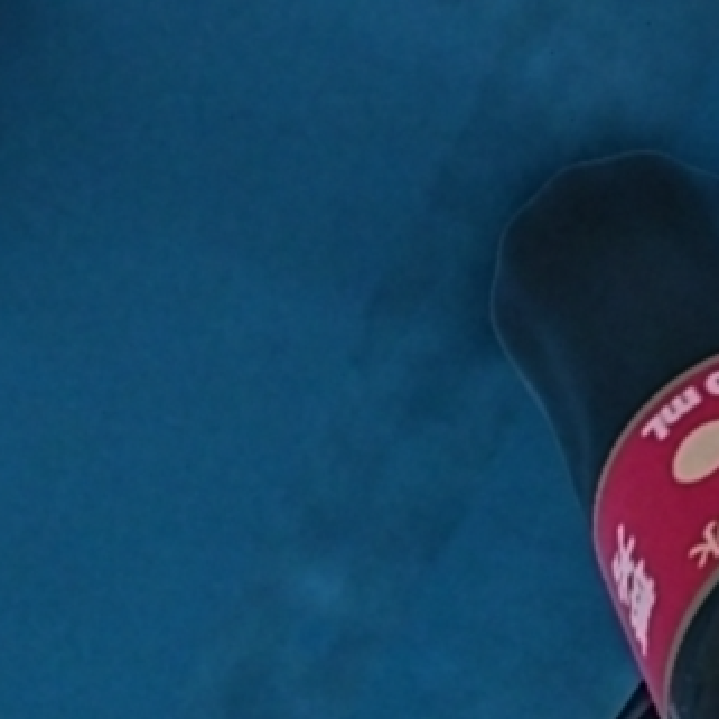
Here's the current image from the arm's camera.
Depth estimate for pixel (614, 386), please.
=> about 10.7 inches
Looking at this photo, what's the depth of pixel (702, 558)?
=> about 8.7 inches
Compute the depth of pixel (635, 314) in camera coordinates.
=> about 11.2 inches
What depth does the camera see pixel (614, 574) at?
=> about 9.9 inches
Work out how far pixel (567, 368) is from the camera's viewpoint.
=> about 11.7 inches
